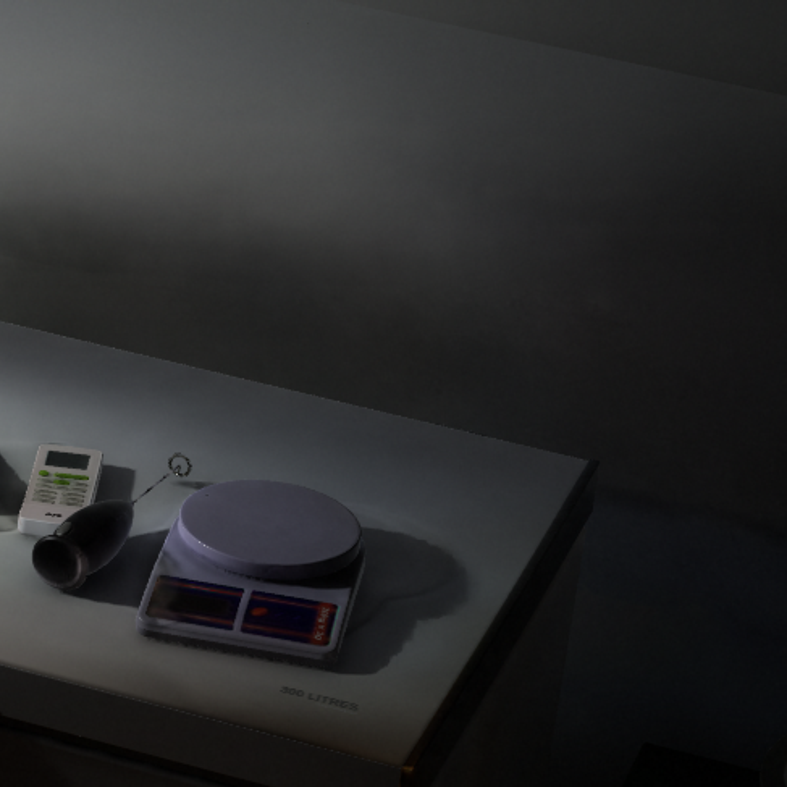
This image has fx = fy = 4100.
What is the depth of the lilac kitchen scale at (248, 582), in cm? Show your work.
Real span ≈ 15.9 cm
Opposite edges: (161, 550), (360, 584)
Span in the image = √((360 - 161)² + (584 - 550)²) = 202 px
Depth = focal length · real span / span in the image = 4100 · 15.9 / 202 = 322.7 cm
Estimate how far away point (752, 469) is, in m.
3.644
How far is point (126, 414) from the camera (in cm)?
350.5
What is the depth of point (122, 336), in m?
3.800
